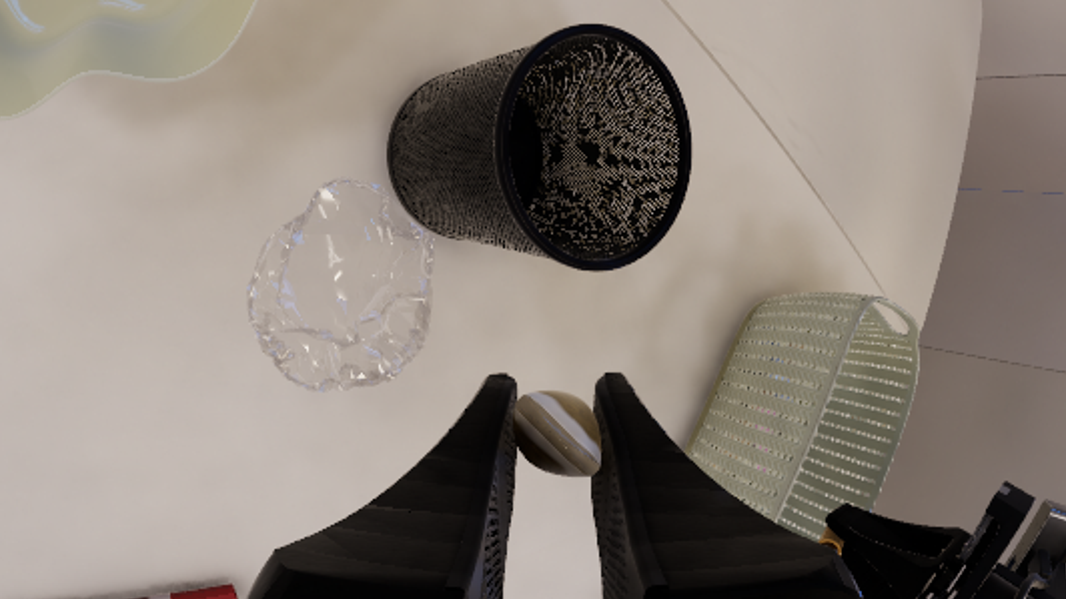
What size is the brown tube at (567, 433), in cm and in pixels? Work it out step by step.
Actual span ≈ 1.3 cm
Opposite edges: (512, 433), (599, 433)
Span in pixels = 599 − 512 = 87 px
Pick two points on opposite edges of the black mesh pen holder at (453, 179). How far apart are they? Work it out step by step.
Actual span ≈ 7.7 cm
Opposite edges: (516, 250), (571, 26)
Span in pixels = √((571 − 516)² + (250 − 26)²) = 231 px
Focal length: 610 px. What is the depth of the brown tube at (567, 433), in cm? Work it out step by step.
Depth = focal length × actual span ÷ span in pixels = 610 × 1.3 ÷ 87 = 9.1 cm
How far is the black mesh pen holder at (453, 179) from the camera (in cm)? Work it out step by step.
Depth = focal length × actual span ÷ span in pixels = 610 × 7.7 ÷ 231 = 20.3 cm
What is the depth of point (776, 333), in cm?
37.2
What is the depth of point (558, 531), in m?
0.335
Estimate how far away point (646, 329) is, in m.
0.361
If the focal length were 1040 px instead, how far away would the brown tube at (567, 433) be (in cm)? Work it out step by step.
Depth = focal length × actual span ÷ span in pixels = 1040 × 1.3 ÷ 87 = 15.5 cm
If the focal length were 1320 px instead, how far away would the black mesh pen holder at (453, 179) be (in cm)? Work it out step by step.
Depth = focal length × actual span ÷ span in pixels = 1320 × 7.7 ÷ 231 = 44.0 cm
